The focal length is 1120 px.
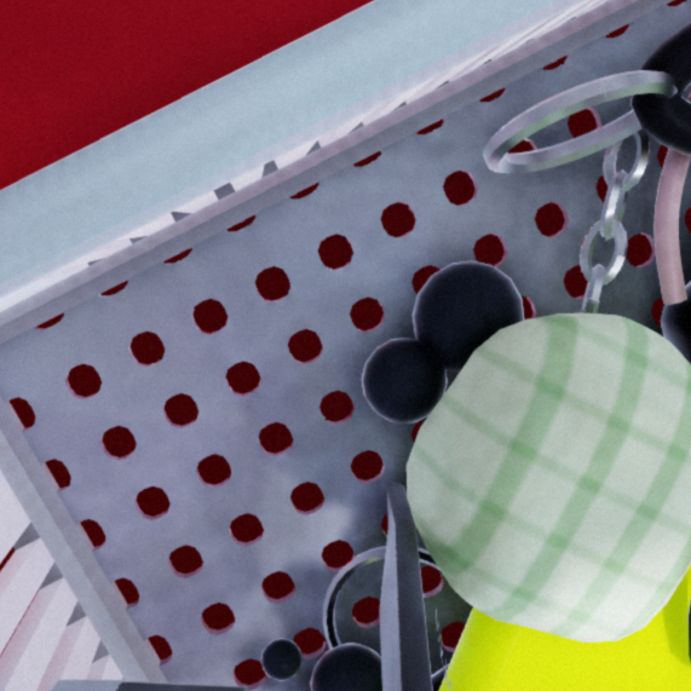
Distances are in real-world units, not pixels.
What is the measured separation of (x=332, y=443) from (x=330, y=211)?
1.21 inches

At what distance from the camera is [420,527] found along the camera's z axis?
122 millimetres

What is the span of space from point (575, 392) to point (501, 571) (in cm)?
2.0

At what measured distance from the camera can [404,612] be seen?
99 millimetres

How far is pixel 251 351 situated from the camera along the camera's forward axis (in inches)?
5.79

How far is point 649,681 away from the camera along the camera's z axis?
12.2 cm

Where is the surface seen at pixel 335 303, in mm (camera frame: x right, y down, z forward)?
(-1, -6, 147)

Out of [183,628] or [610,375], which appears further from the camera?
[183,628]

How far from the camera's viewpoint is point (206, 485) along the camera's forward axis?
14.9 cm

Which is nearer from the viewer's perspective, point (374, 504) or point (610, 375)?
point (610, 375)

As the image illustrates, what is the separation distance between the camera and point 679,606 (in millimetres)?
121

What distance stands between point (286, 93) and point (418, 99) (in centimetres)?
4.6

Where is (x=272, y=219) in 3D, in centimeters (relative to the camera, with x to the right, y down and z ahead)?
(-0.9, -1.6, 14.5)

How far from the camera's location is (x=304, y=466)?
5.89 inches

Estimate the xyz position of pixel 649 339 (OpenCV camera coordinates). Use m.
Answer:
(0.032, -0.001, 0.115)

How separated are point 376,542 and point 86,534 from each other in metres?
0.039

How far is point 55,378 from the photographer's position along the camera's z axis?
0.145 m

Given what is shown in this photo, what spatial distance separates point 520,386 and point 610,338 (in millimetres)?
11

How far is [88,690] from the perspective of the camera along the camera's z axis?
83 millimetres

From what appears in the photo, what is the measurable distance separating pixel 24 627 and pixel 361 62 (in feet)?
0.246
